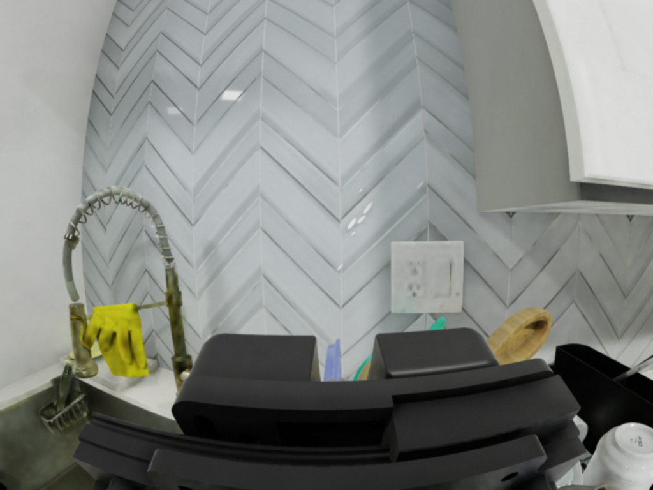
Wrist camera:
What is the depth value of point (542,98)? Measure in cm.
It's roughly 20.8 cm from the lens.

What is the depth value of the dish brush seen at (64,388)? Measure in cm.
It's roughly 47.7 cm from the lens.

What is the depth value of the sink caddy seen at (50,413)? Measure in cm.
It's roughly 43.5 cm from the lens.

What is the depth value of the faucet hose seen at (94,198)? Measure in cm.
It's roughly 38.0 cm from the lens.

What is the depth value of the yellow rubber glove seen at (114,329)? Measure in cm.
It's roughly 40.1 cm from the lens.

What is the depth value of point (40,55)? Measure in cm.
It's roughly 42.0 cm from the lens.

